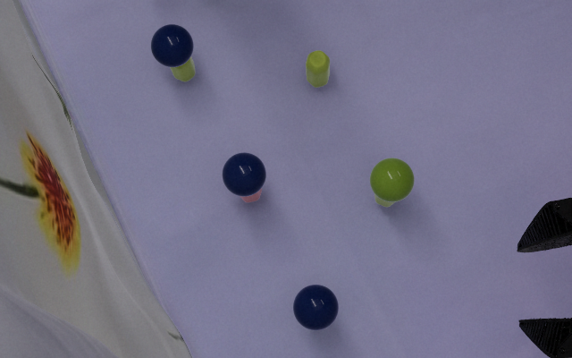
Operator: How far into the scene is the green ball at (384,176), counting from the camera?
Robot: 29.6in
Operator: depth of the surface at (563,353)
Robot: 25.3in
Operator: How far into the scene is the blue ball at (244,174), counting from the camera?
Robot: 29.7in
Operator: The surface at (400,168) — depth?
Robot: 29.6in
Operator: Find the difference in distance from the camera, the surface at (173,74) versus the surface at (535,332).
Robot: 6.9in
